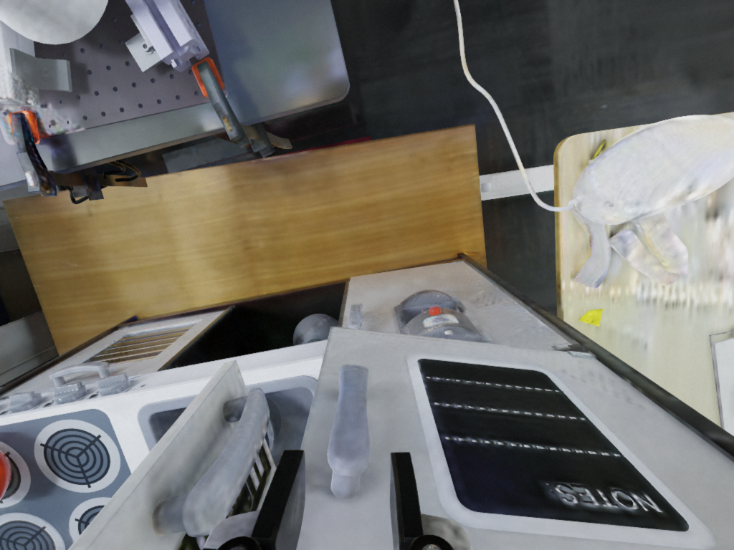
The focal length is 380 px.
[request] distance camera the hob knob at (122,380)
[reply] about 55.8 cm
[request] Say how far the hob knob at (122,380) is from pixel (136,548).
[reply] about 49.9 cm
[request] Quick one: pixel (726,348) or pixel (451,369), which is farther out from the camera?
[reply] pixel (726,348)
